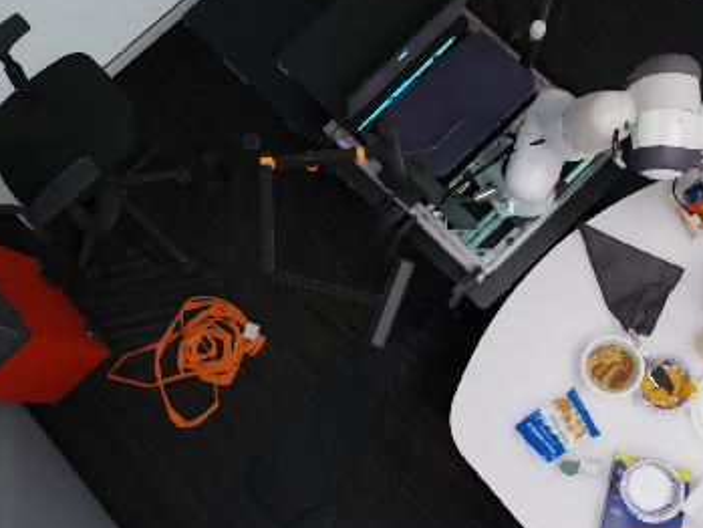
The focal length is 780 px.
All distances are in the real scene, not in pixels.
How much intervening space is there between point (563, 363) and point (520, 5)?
162.4 centimetres

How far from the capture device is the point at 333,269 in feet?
9.513

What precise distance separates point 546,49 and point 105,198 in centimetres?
171.9

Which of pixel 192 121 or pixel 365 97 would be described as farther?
pixel 192 121

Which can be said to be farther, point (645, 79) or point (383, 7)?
point (383, 7)

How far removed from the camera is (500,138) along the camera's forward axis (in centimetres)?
201.1

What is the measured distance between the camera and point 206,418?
2.847 m

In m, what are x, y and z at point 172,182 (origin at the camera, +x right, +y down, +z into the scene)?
(-0.701, -0.318, 3.053)

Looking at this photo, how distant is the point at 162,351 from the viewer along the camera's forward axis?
9.572ft

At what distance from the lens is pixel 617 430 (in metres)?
1.958

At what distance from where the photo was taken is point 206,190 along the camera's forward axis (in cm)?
302.8

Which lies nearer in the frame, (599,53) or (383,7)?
(383,7)

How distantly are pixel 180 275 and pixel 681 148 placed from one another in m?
2.075

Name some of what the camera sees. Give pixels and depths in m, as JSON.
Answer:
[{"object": "patterned bowl", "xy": [651, 494], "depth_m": 1.872}, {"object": "dark rounded rectangular slab", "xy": [474, 73], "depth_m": 1.914}, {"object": "black rectangular panel", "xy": [375, 33], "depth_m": 1.993}, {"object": "chair", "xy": [85, 119], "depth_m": 2.644}]

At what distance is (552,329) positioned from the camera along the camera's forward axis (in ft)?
6.657

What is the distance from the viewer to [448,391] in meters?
2.755

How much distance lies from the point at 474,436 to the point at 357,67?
3.261 feet

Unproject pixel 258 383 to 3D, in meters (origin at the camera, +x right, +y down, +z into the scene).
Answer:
(-0.340, 0.440, 2.848)
